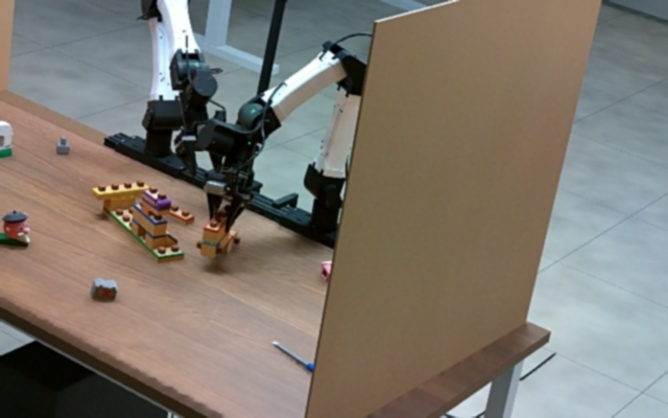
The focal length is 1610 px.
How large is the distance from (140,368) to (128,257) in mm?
454

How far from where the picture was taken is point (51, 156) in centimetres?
382.7

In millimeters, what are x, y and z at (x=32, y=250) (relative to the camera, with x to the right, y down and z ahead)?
(-629, 86, 3372)

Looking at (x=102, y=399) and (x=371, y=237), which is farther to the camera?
(x=102, y=399)

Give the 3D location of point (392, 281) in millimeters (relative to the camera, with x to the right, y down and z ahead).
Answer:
(105, 129, 2865)

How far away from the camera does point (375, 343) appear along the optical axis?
2.90 m

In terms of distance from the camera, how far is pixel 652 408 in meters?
4.71

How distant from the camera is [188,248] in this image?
3498mm

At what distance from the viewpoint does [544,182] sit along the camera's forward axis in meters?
3.24

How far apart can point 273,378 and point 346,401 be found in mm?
211

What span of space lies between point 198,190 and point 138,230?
1.140 feet

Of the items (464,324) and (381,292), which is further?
(464,324)

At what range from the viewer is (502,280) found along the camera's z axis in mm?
3248

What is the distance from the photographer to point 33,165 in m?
3.76

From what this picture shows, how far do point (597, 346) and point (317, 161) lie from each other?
1.76 m

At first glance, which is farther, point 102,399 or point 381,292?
point 102,399

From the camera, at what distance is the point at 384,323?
2.90 m
